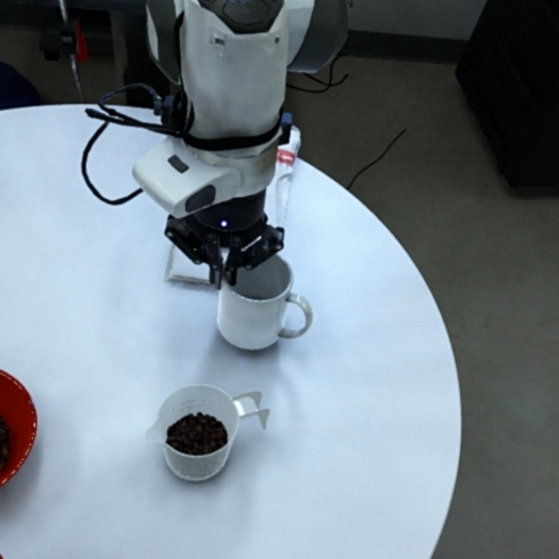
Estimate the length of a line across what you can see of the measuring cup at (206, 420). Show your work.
True size ≈ 8.3 cm
Edge pixels: (178, 388), (230, 447)
Size in the image = √((230 - 178)² + (447 - 388)²) = 79 px
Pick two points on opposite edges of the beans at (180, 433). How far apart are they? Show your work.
True size ≈ 3.7 cm
Edge pixels: (169, 442), (197, 421)
Size in the image = √((197 - 169)² + (442 - 421)²) = 35 px
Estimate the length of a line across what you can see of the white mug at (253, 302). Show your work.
True size ≈ 10.4 cm
Edge pixels: (218, 307), (303, 296)
Size in the image = √((303 - 218)² + (307 - 296)²) = 86 px
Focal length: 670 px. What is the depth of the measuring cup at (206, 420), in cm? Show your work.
Depth = focal length · true size / size in the image = 670 · 8.3 / 79 = 70.4 cm
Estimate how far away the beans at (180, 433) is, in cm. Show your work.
Depth = focal length · true size / size in the image = 670 · 3.7 / 35 = 70.8 cm
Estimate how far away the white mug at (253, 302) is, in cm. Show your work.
Depth = focal length · true size / size in the image = 670 · 10.4 / 86 = 81.0 cm
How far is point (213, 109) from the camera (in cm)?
53.3
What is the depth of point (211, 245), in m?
0.698
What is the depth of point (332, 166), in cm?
213.8
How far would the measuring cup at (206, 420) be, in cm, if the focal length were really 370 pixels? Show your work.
Depth = focal length · true size / size in the image = 370 · 8.3 / 79 = 38.9 cm
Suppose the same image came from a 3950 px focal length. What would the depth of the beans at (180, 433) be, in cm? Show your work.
Depth = focal length · true size / size in the image = 3950 · 3.7 / 35 = 417.6 cm
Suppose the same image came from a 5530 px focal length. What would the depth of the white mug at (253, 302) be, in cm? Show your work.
Depth = focal length · true size / size in the image = 5530 · 10.4 / 86 = 668.7 cm
